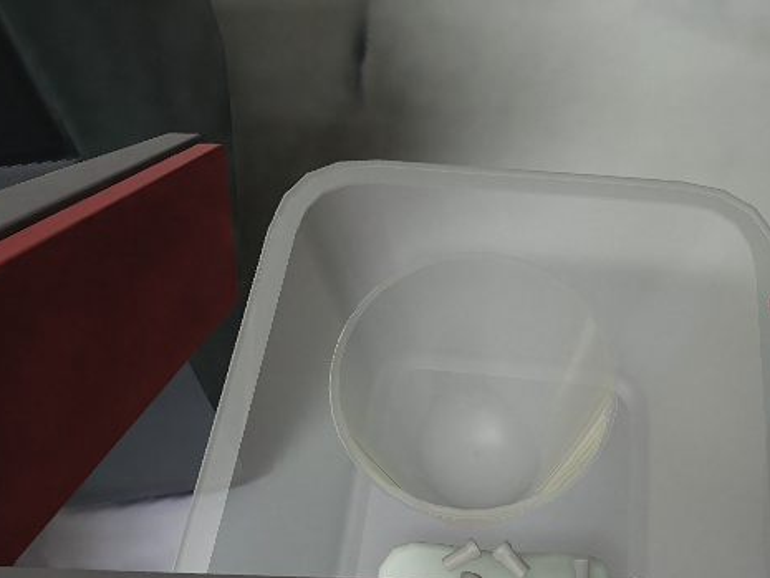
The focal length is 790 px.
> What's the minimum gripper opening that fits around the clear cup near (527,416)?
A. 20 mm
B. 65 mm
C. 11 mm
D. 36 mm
B. 65 mm
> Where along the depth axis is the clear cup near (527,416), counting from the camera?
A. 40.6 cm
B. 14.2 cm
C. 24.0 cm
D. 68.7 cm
C. 24.0 cm
